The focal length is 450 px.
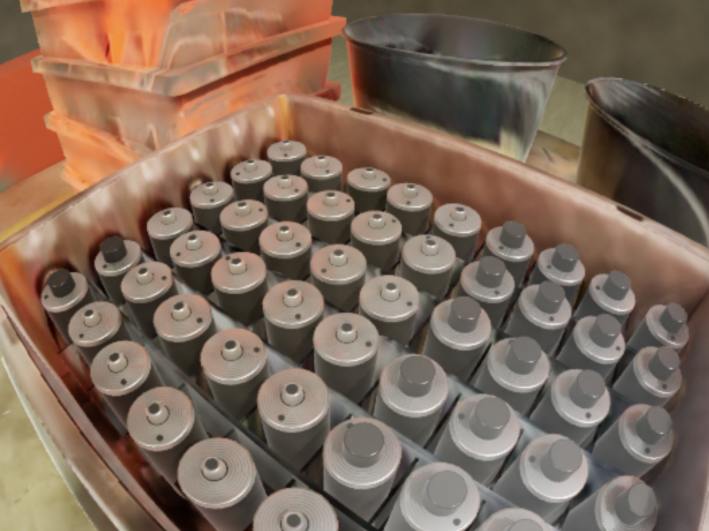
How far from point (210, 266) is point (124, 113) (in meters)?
0.312

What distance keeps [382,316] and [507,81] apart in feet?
0.699

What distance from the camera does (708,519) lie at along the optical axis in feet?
0.376

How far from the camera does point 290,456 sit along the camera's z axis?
208 mm

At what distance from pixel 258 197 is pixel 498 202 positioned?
0.185 m

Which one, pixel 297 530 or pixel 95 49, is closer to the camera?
pixel 297 530

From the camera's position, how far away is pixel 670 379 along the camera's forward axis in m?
0.206

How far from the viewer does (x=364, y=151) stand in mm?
362

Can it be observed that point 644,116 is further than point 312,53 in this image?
No

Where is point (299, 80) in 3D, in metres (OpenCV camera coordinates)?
(-0.068, -0.241, 0.545)

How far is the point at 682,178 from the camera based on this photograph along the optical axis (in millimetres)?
241

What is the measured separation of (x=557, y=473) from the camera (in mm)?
163

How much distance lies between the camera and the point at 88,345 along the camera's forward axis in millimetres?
214

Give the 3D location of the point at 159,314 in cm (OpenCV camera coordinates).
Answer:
(-10.8, 2.7, 23.1)

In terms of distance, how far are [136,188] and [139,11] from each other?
21.5cm

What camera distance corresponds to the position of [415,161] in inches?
13.31

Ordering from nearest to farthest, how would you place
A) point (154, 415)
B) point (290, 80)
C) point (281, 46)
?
point (154, 415), point (281, 46), point (290, 80)

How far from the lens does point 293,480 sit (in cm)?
18.9

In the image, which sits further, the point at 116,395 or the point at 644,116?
the point at 644,116

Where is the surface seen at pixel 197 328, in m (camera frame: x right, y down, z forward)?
(-0.083, 0.033, 0.227)

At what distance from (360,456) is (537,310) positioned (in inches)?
5.38

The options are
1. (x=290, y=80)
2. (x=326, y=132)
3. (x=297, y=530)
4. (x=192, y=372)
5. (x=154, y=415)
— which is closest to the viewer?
(x=297, y=530)

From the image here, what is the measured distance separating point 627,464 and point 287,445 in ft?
0.563
